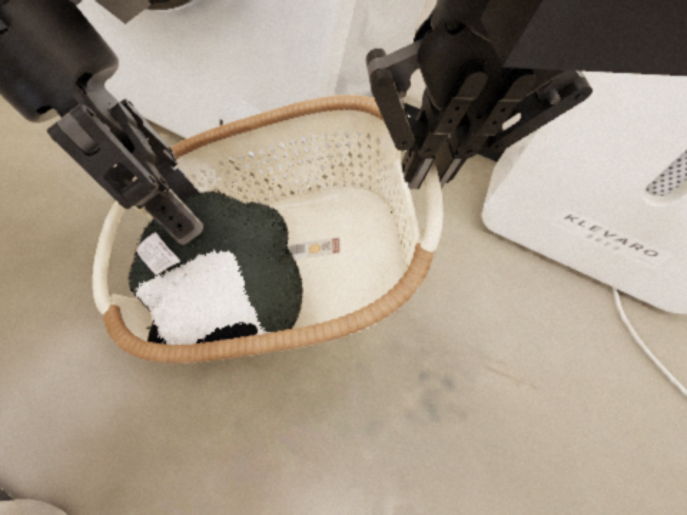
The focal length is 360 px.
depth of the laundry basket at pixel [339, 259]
~393 millimeters

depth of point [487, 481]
~365 millimeters

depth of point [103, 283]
~302 millimeters

